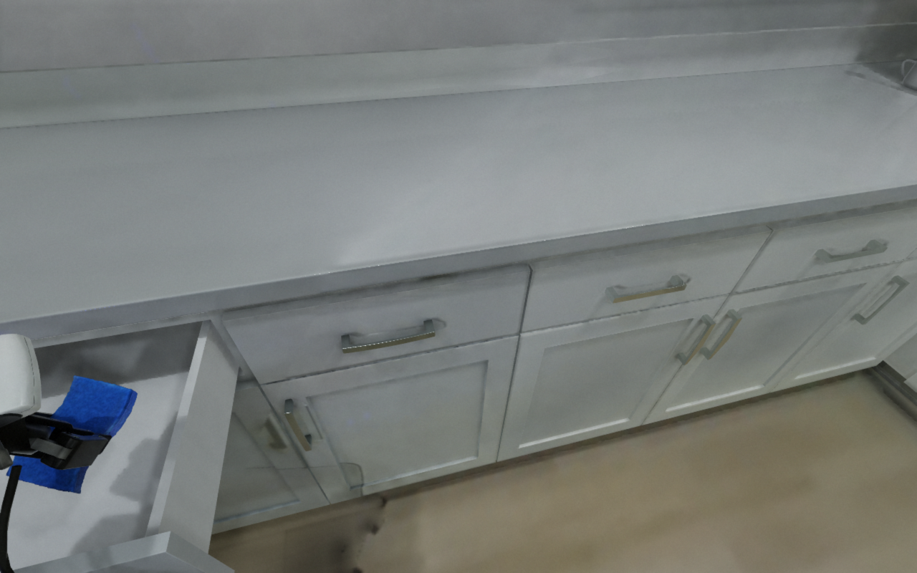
<question>What's the overall length of the drawer @ (347, 336) (inches)? A rough figure will do. Say it as you would aloud.</question>
<answer>eighteen inches</answer>
<question>Which object lies further away from the lens, the cupboard door @ (396, 426) or the blue sponge @ (89, 400)?</question>
<answer>the cupboard door</answer>
